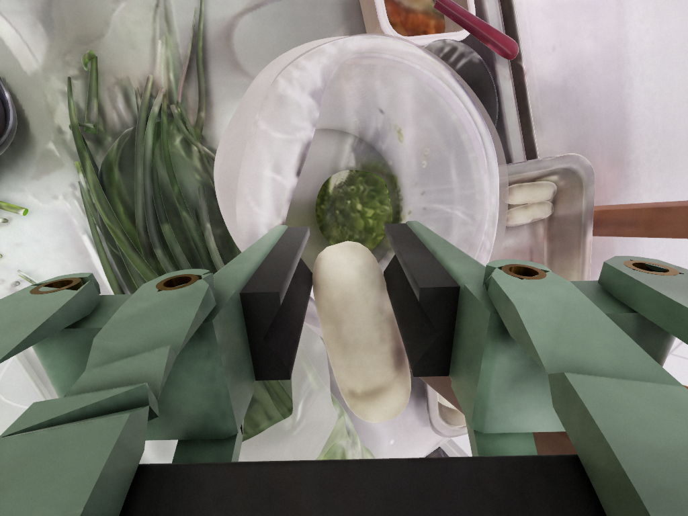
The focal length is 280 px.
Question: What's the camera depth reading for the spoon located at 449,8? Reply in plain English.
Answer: Relative to the camera, the spoon located at 449,8 sits at a depth of 266 mm.

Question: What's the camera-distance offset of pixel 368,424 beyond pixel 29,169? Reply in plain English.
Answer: The additional distance from the camera to pixel 368,424, beyond pixel 29,169, is 132 mm.

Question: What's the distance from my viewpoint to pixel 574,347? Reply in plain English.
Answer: From the lens, pixel 574,347 is about 29 mm away.

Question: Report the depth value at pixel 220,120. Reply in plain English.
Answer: Along the camera's viewing axis, pixel 220,120 is 255 mm out.

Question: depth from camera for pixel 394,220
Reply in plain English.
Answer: Seen from the camera, pixel 394,220 lies at a depth of 277 mm.

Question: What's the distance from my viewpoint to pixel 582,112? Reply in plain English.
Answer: In this image, the depth of pixel 582,112 is roughly 355 mm.

